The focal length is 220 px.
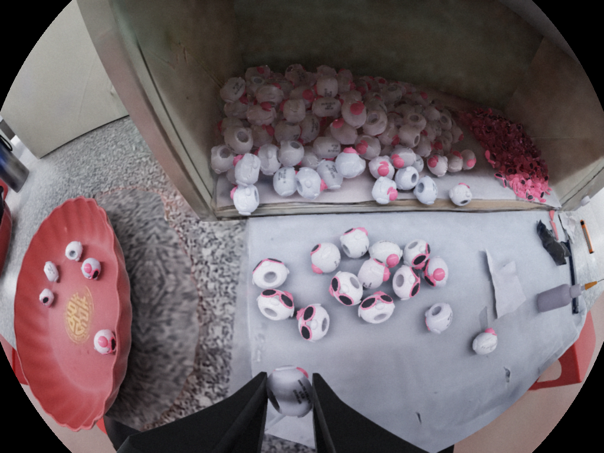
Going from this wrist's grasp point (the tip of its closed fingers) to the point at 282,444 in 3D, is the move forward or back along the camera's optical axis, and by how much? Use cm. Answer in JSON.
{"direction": "forward", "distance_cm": 2.6}

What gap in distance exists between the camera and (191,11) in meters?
0.097

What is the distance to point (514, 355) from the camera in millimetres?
131

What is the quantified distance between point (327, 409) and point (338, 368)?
109 mm

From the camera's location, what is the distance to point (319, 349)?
152 millimetres

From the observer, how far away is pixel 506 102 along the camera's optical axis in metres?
0.288

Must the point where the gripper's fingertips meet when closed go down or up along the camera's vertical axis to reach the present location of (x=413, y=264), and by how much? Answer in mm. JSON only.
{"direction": "up", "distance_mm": 44}

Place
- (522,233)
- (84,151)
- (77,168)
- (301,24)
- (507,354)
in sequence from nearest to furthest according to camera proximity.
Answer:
(507,354) → (522,233) → (301,24) → (77,168) → (84,151)

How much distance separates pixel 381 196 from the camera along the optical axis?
178mm

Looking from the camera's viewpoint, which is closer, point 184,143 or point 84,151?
point 184,143

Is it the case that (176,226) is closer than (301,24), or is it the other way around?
(176,226)

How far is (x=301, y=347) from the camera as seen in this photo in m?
0.153

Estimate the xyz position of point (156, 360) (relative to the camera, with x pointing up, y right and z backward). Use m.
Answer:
(-0.119, -0.129, -0.142)

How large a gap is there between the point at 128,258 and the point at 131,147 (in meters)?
0.190

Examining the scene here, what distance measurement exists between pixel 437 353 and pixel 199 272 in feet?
0.726

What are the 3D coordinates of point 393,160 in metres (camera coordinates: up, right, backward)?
(0.061, 0.085, -0.187)

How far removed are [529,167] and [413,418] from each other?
1.215 feet

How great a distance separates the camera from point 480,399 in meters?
0.117

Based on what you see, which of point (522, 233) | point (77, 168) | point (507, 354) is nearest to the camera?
point (507, 354)

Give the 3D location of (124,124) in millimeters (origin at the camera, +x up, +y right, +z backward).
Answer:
(191, -331, -291)

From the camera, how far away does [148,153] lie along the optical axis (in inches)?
9.79

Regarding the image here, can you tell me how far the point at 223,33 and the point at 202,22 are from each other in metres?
0.069

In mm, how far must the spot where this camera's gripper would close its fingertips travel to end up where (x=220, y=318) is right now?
95

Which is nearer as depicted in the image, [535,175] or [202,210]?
[202,210]

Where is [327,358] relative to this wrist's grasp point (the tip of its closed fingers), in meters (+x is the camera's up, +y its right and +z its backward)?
(-0.026, 0.025, -0.059)

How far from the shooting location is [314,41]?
247 millimetres

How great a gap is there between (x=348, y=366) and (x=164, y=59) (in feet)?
0.799
